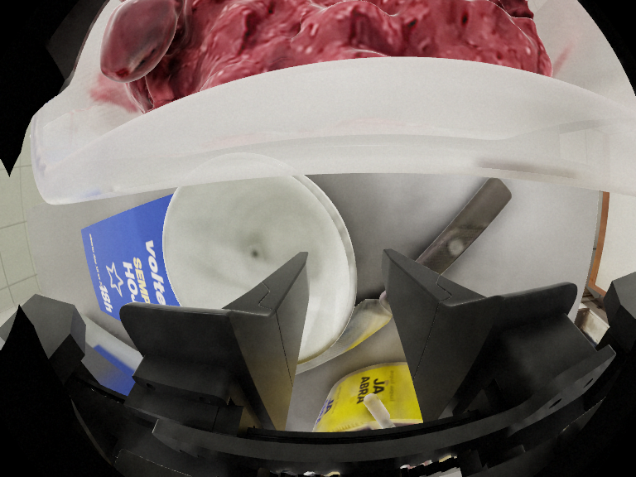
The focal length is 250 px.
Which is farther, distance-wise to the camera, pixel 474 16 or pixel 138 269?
pixel 138 269

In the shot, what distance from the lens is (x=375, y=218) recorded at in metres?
0.143

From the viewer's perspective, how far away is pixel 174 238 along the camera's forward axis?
0.120 metres

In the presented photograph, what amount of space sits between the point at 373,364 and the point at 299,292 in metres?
0.119

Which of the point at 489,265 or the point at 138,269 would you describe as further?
the point at 138,269

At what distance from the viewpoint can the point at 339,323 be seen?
0.319 ft

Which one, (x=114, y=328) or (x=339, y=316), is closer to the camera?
(x=339, y=316)

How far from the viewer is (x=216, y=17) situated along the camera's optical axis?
102 millimetres

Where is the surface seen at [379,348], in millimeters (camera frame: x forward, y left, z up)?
(161, -43, -77)

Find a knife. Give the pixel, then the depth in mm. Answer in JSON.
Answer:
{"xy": [458, 233], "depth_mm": 120}

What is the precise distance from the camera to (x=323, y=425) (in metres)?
0.134

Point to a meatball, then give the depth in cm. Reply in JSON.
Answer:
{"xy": [135, 37], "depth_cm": 7.3}

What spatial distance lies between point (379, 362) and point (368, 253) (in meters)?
0.084

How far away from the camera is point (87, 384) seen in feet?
0.136

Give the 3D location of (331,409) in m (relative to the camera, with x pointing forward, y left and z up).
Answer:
(0.147, -0.010, -0.119)

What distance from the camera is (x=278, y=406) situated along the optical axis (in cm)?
6.1

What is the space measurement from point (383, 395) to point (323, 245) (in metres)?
0.102

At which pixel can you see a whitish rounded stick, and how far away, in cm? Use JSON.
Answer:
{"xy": [372, 399], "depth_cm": 11.3}

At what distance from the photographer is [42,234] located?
38.0 cm

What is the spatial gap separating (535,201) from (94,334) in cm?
54.4
